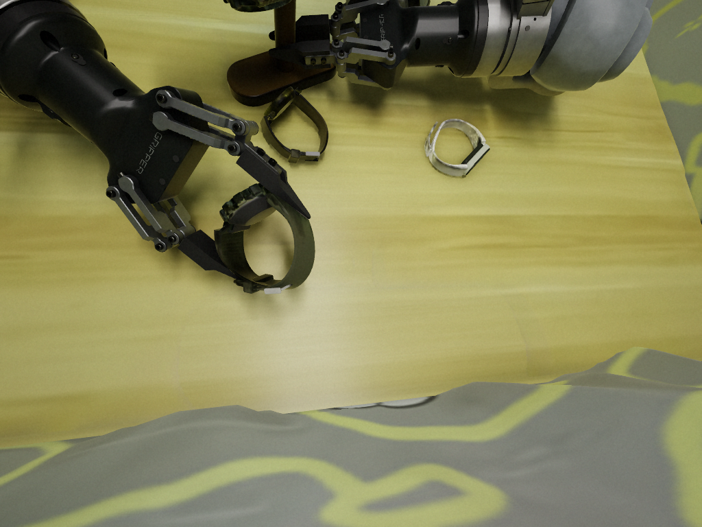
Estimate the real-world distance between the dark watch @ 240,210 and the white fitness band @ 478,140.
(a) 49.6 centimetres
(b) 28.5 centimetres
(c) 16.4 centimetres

(b) 28.5 centimetres

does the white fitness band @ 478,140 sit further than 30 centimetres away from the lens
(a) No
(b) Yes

(b) Yes

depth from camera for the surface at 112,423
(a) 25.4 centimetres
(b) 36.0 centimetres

(a) 25.4 centimetres

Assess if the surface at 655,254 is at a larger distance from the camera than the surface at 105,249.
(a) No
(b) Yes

(b) Yes

